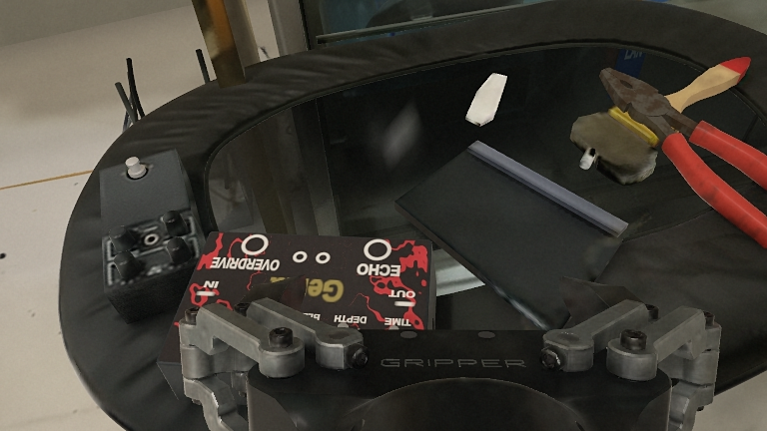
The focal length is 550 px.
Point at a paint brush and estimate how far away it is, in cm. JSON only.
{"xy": [623, 160], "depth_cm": 42.3}
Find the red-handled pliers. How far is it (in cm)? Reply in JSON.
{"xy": [621, 84], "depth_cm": 45.7}
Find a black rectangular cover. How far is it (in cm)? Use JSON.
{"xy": [521, 265], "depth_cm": 35.8}
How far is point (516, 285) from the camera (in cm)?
34.7
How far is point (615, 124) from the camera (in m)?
0.451
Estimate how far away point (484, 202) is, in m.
0.399
